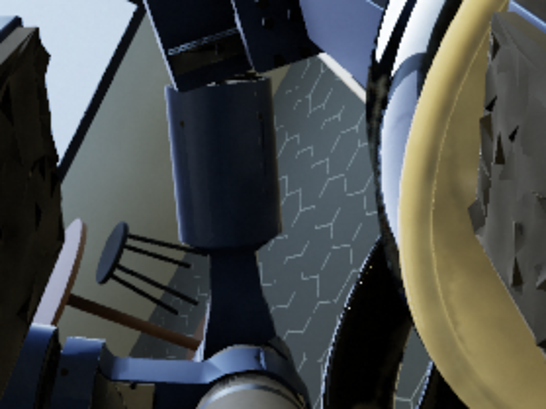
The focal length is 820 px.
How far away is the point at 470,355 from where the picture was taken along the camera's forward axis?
118 mm

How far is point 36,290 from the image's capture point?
0.079 m

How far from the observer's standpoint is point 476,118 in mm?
162

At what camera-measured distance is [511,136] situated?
3.06 inches

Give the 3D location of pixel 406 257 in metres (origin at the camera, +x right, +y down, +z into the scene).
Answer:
(0.017, 0.007, 0.105)

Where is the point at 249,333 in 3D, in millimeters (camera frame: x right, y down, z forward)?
(-14, 73, 475)

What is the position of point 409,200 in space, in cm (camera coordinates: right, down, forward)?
(1.6, -0.1, 10.1)

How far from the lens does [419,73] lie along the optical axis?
9.9cm

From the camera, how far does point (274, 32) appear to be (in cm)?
24.1

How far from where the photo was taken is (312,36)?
238 mm

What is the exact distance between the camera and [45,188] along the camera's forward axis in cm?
8.4

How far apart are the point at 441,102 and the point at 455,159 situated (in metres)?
0.066

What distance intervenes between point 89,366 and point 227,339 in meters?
0.088

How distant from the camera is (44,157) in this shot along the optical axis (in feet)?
0.271

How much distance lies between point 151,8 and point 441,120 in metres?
0.166

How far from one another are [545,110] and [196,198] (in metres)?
0.379
